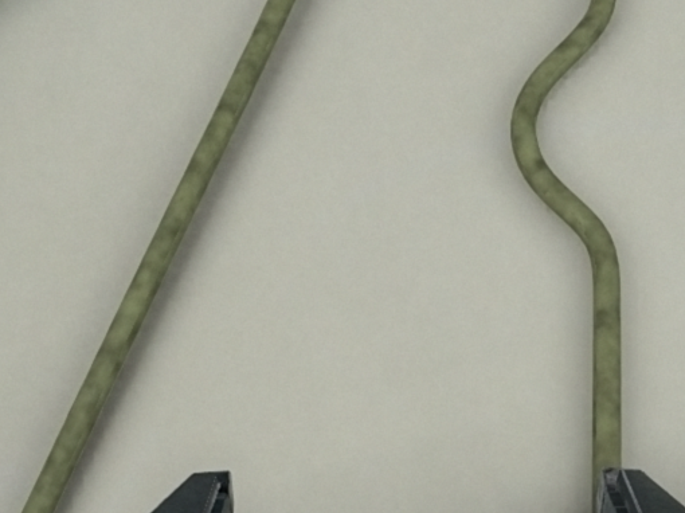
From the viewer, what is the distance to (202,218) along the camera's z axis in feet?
0.577

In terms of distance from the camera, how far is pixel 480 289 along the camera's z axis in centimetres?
16.9

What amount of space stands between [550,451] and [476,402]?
0.012 m

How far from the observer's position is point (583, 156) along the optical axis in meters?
0.177

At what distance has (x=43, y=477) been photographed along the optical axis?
0.507 ft

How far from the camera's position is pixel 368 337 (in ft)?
0.548

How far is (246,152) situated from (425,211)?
0.030 m

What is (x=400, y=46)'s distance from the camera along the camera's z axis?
187 mm

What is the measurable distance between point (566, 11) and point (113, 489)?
0.103 meters

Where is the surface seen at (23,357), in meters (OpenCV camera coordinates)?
(-0.046, 0.015, 0.168)

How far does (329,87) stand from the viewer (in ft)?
0.604

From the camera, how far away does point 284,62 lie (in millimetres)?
186

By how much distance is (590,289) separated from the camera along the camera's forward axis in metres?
0.168

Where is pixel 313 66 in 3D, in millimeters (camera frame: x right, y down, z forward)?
(-5, -30, 186)

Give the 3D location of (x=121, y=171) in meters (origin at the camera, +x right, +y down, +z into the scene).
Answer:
(-0.034, -0.013, 0.180)
